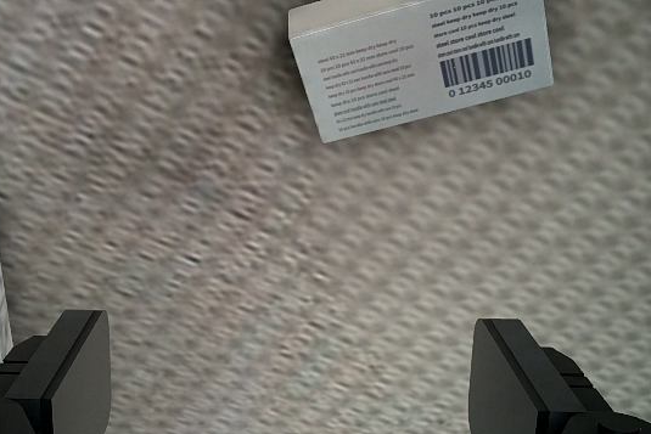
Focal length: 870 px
Operator: Give me the fingertip distance to the point at column 348, row 7. Round it. Say it as you would aloud.
Robot: nine centimetres
Operator: What's the remaining forward stroke to the point at column 510, row 29? Round it. Say it as you would aloud.
Robot: six centimetres
Operator: pointing line of jaws within 4 centimetres of the point at column 510, row 29
Robot: no
Operator: Does the hand have to go higher or lower in its camera image to point at the point at column 539, row 18?
Robot: up
Operator: Robot, how far forward along the gripper's axis is the point at column 539, row 18 from your fingertips? Round it. Say it as you would aloud.
Robot: six centimetres
Operator: Lateral shift needed to align the end effector with the point at column 539, row 18? Round it. Say it as you would aloud.
Robot: right by five centimetres
